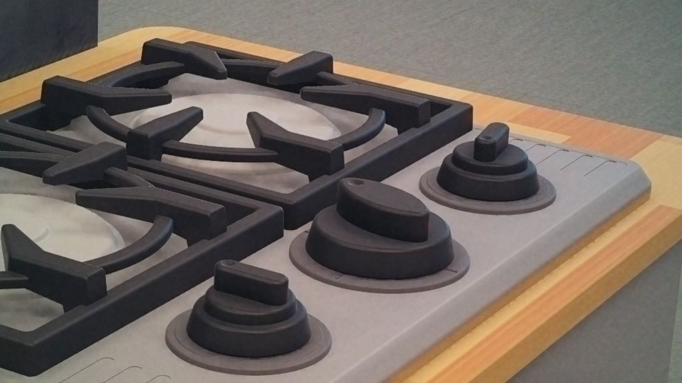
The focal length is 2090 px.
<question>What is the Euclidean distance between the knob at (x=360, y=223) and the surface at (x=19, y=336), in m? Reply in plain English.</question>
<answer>0.131 m or so.</answer>
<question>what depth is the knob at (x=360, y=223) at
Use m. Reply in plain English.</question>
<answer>Approximately 0.664 m.</answer>
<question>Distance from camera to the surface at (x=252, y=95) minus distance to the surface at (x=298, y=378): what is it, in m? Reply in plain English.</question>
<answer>The surface at (x=252, y=95) is 0.219 m farther back.</answer>
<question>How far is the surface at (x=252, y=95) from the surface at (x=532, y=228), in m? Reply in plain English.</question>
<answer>About 0.149 m, straight-line.</answer>
